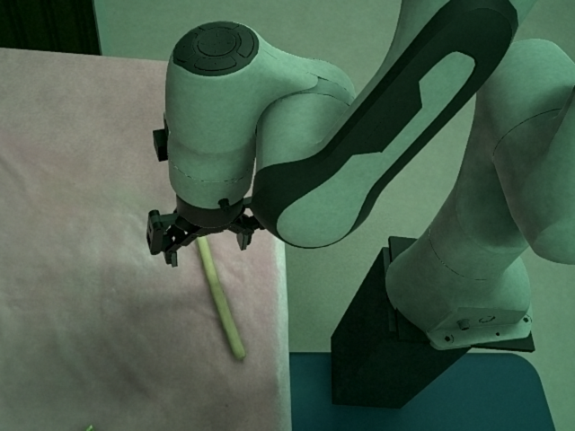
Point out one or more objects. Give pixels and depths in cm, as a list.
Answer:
- wooden stick [212, 270]: 79.6 cm

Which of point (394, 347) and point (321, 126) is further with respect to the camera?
point (394, 347)

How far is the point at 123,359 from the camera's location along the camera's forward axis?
2.376ft

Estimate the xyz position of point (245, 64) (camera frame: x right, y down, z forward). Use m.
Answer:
(-0.033, -0.121, 0.449)

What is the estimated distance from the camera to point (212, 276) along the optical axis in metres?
0.791

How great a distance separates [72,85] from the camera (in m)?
0.968

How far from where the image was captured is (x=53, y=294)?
75.8 cm

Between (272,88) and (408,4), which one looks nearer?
(408,4)

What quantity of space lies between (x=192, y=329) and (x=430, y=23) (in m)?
0.537

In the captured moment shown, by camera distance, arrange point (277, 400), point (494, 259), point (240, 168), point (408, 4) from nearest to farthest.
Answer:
1. point (408, 4)
2. point (240, 168)
3. point (494, 259)
4. point (277, 400)

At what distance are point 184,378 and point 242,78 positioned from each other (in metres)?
0.429

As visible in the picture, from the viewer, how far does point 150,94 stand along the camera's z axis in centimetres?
98.3

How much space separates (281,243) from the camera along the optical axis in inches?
33.75

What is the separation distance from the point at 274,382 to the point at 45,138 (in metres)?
0.527

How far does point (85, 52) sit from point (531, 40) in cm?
132.4

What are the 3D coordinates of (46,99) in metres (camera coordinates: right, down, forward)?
(-0.403, -0.195, 0.943)

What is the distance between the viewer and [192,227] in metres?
0.653

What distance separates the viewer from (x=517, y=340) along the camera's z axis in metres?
0.816
